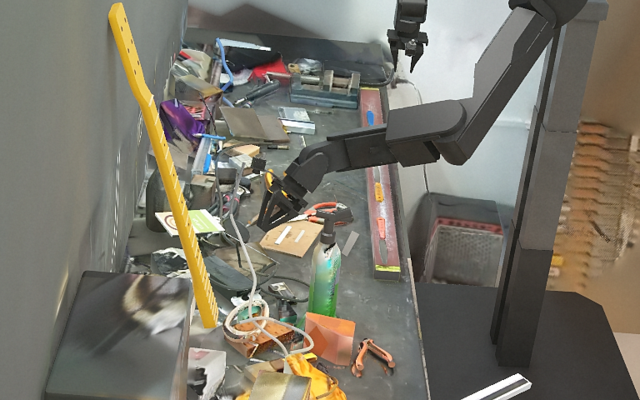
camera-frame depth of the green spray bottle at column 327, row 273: 2.38 m
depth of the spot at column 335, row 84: 3.38 m
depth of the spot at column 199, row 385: 2.19 m
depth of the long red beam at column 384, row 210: 2.80 m
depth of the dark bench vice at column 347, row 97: 3.32 m
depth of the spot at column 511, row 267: 3.16 m
